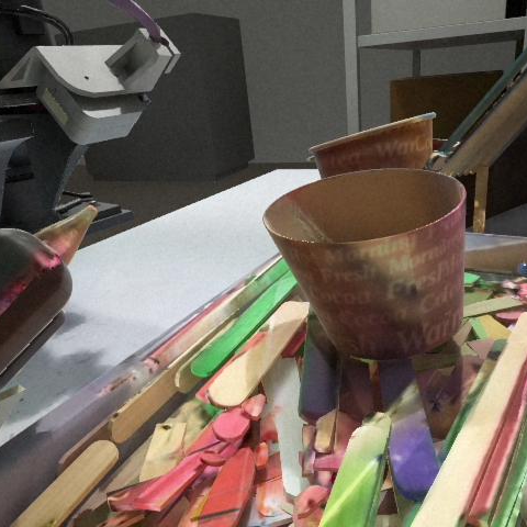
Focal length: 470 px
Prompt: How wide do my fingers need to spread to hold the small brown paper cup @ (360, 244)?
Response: 5.9 centimeters

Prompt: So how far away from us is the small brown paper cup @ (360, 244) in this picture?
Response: 13.8 centimeters

